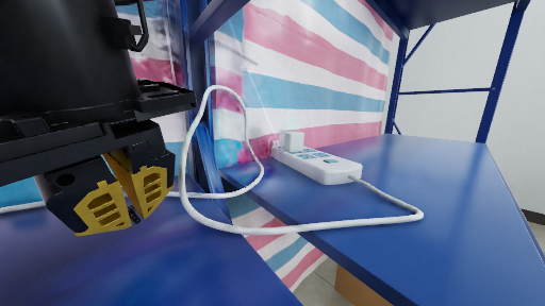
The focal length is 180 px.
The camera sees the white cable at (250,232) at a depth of 172 millimetres.
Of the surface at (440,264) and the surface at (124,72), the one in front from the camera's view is the surface at (124,72).
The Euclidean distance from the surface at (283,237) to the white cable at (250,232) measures 453 millimetres.
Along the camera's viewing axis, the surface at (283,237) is 578 millimetres out.
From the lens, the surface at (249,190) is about 274 millimetres away.
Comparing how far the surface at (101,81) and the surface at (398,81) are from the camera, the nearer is the surface at (101,81).
